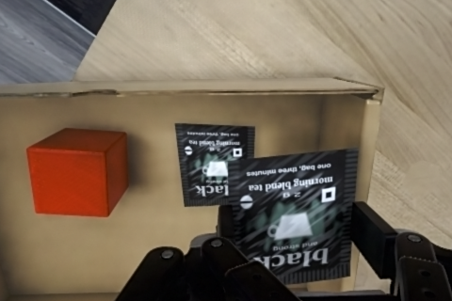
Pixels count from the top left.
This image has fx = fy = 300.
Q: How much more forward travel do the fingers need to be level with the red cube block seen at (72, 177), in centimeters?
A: 4.1
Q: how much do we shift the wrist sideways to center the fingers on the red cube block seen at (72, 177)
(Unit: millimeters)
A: left 140
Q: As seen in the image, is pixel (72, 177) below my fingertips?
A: no
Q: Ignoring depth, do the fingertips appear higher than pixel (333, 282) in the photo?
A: yes
